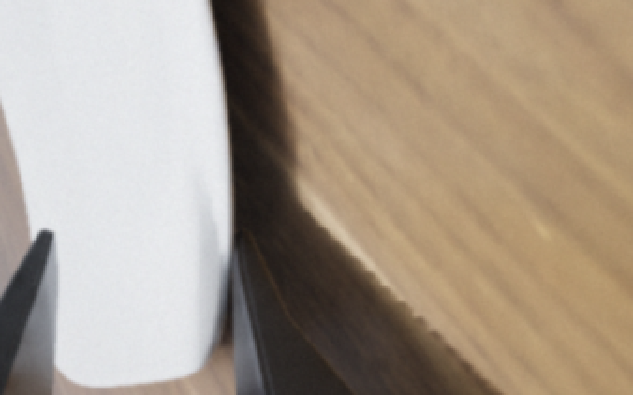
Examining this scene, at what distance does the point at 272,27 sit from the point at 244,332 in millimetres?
63

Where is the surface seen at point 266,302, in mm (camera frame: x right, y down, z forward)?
(-9, 18, 146)

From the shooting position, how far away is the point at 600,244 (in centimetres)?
11.3

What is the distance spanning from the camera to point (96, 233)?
0.299 metres

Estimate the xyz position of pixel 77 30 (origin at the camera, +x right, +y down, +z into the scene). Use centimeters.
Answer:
(-8.1, -5.6, 27.8)

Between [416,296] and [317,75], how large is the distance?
45mm

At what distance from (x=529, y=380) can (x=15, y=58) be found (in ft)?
0.884

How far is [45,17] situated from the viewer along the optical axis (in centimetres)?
30.9

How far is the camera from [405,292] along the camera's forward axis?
151mm

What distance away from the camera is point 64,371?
12.13 inches

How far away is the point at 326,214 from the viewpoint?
0.169 metres

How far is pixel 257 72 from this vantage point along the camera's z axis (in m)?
0.182

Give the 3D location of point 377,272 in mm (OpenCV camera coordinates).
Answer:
(11, 14, 158)

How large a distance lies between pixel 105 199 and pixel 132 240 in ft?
0.092

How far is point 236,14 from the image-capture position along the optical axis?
0.605 feet

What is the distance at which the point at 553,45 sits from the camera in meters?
0.112
